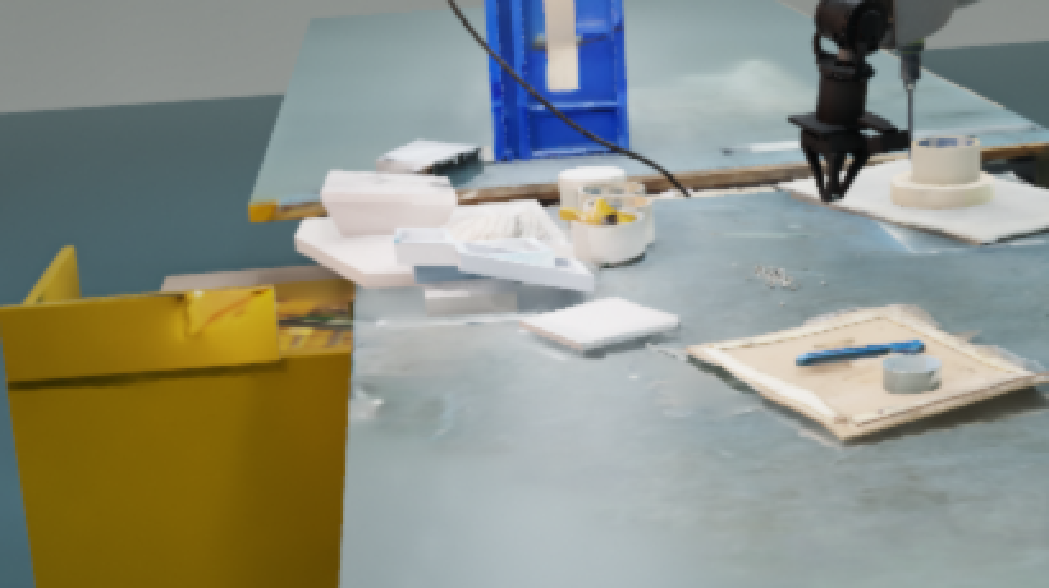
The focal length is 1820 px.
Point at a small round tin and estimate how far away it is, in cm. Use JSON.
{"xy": [894, 382], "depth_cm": 162.8}
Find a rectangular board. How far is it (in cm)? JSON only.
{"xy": [983, 371], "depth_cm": 167.8}
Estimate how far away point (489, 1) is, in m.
2.77
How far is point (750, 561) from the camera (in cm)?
132.1
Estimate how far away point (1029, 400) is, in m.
1.62
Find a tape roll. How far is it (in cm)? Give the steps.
Pixel: (950, 162)
Opposite edges: (911, 161), (979, 161)
Span in pixels = 979 - 911 = 68 px
Physical span ≈ 8.4 cm
Distance from the camera = focal length * physical span / span in pixels = 1820 * 8.4 / 68 = 224.8 cm
